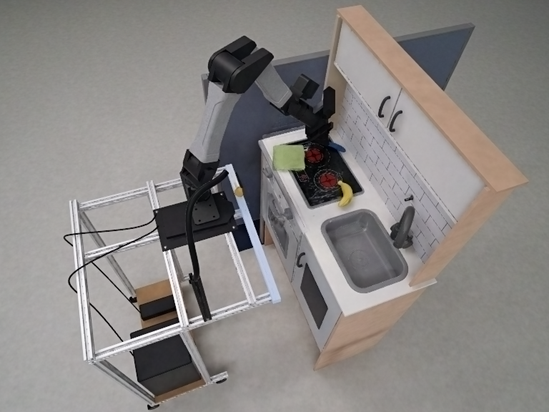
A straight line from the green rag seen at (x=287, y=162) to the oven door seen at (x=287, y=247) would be 0.31m long.
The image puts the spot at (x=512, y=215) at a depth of 2.02m.
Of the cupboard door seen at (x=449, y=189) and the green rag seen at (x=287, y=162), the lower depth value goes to the cupboard door.
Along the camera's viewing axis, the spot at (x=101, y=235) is 1.86m out.
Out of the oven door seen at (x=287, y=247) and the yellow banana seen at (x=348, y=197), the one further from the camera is the oven door.
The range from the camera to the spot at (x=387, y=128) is 0.96m.
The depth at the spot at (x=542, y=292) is 1.78m.
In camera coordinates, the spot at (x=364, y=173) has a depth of 1.26m.
